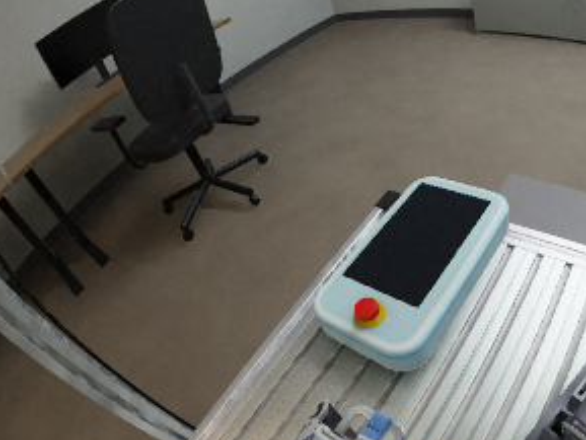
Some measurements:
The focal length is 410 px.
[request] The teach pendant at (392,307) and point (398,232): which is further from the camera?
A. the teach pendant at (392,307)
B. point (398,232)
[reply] B. point (398,232)
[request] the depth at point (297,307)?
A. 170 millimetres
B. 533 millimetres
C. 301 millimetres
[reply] B. 533 millimetres
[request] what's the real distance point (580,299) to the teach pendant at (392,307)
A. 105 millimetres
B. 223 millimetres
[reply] B. 223 millimetres
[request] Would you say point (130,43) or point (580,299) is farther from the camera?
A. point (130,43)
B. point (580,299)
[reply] A. point (130,43)
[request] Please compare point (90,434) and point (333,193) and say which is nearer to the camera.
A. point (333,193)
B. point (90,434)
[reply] B. point (90,434)
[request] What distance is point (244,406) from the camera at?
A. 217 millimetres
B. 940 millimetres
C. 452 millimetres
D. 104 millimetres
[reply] C. 452 millimetres
